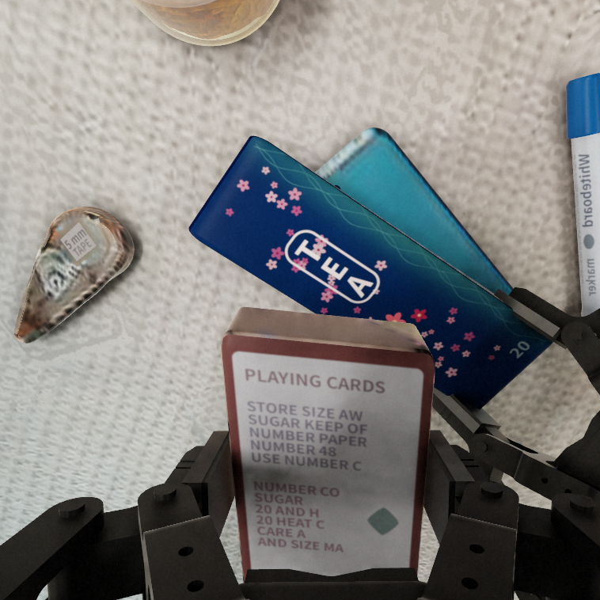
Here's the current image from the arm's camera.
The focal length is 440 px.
Operator: In this picture, how far from the camera is the spot at pixel (x=217, y=222) in millimetres?
Robot: Approximately 194 mm
Operator: closest to cam between the spot at pixel (x=1, y=210) and the dark blue box at (x=324, y=275)?
Robot: The dark blue box at (x=324, y=275)
Operator: How much distance separates the camera from the spot at pixel (x=335, y=35) in millimetres?
Robot: Approximately 210 mm
Operator: So how far away from us is the spot at pixel (x=32, y=2) in this picture in millimetres?
Robot: Approximately 211 mm
Operator: What depth would a depth sensor at the camera report for the spot at pixel (x=487, y=19) in millimetres?
Robot: Approximately 206 mm
Operator: Say the depth of the spot at pixel (x=280, y=218). Measure in millimetres.
Robot: Approximately 193 mm
